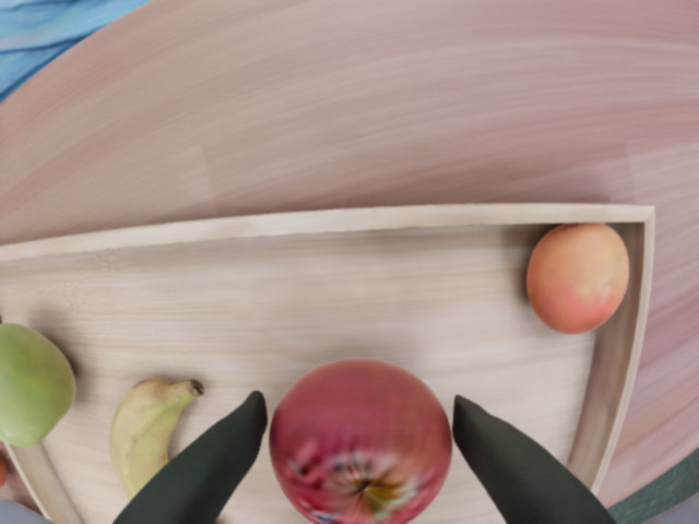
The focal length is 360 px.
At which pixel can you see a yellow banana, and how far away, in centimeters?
[135,418], 14.7 centimeters

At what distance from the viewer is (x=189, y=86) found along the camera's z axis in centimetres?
15.3

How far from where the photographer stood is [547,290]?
0.136 meters

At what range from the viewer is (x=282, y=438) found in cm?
11.4

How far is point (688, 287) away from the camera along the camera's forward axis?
172mm

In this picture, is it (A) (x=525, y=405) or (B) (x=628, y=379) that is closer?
(B) (x=628, y=379)

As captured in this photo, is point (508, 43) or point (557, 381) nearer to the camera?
point (508, 43)

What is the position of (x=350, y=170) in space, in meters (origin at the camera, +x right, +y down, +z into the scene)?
(0.000, -0.042, 0.161)

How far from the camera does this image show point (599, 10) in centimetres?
14.4

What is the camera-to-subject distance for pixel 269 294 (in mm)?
167

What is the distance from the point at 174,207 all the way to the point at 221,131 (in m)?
0.045

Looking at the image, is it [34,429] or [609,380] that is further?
[609,380]

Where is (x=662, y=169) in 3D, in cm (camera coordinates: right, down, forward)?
(19.8, -5.8, 16.0)

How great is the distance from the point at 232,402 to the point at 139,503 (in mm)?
108

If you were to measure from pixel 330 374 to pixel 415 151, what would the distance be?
10.6cm

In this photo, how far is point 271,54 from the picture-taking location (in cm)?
15.1

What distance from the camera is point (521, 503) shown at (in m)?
0.077

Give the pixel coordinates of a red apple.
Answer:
(318, 440)

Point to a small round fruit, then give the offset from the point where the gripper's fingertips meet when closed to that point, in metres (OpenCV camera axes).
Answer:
(589, 283), offset (0.094, -0.053, -0.021)

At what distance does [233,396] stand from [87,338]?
9.8cm
